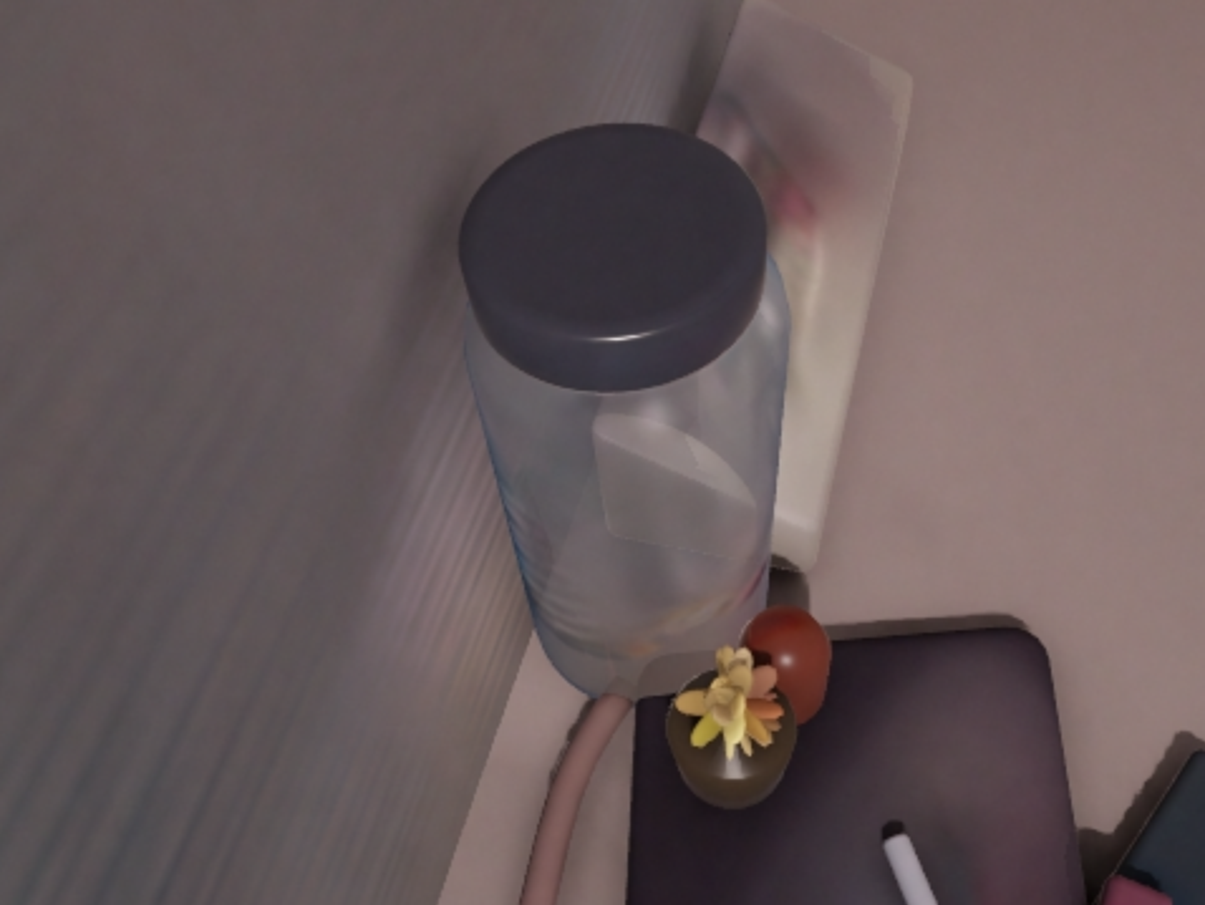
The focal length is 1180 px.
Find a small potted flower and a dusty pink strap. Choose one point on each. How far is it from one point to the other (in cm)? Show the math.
Small potted flower: at (747, 747), depth ≈ 32.5 cm
Dusty pink strap: at (530, 901), depth ≈ 34.7 cm
Difference in the image plane ≈ 7.9 cm
Depth difference = 34.7 − 32.5 = 2.2 cm
Straight-line distance = √(difference in the image plane² + depth difference²) = √(7.9² + 2.2²) = 8.2 cm
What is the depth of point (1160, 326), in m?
0.459
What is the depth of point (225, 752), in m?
0.219
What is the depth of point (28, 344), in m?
0.149
